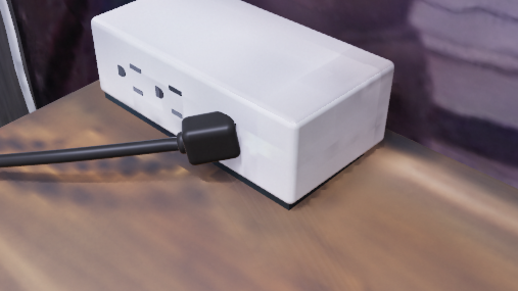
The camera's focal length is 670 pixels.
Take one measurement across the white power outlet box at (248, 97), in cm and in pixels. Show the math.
Real size: about 15.1 cm
Endpoints: (93, 35), (370, 147)
Apparent size = sqrt((370 - 93)^2 + (147 - 35)^2) = 299 px
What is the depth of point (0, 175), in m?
0.326
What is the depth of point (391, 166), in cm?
31.9
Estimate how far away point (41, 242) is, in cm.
28.9
